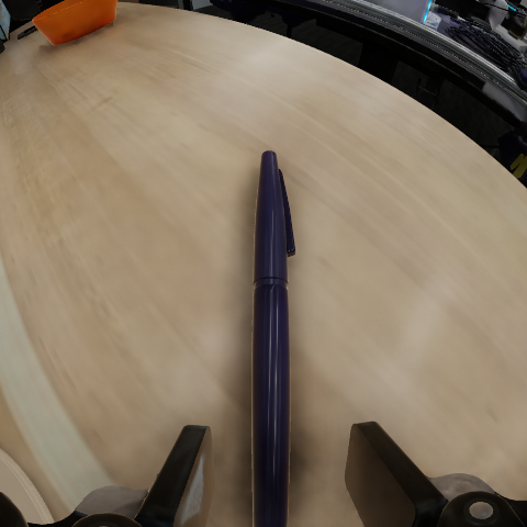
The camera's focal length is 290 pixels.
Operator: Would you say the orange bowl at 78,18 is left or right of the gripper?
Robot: left
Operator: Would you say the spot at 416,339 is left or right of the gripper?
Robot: right
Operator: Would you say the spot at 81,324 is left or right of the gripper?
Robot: left
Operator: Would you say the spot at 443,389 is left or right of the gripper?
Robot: right
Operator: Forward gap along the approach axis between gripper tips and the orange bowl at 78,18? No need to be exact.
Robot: around 0.12 m
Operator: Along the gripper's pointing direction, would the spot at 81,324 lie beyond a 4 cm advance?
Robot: no
